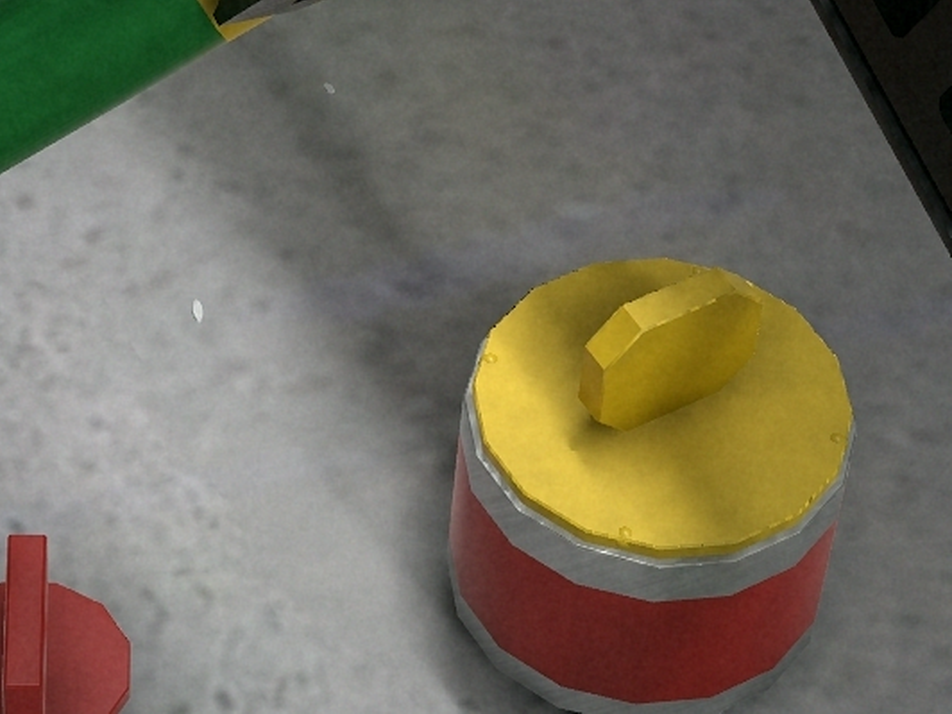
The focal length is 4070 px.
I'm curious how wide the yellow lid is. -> 48 mm
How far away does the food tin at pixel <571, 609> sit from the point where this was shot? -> 518 mm
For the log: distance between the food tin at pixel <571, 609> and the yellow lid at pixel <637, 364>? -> 34 mm
